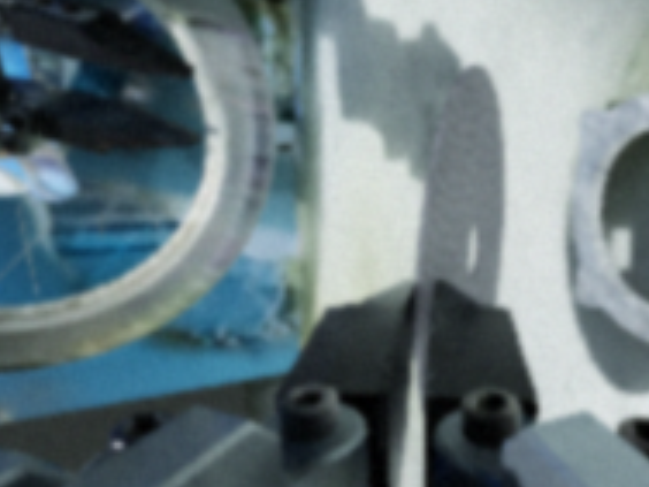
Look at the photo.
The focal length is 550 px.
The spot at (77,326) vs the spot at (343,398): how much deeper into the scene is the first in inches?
26.5 inches
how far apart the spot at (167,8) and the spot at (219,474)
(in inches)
26.1 inches
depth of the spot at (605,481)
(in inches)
1.2 inches
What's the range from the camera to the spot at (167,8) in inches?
24.8 inches
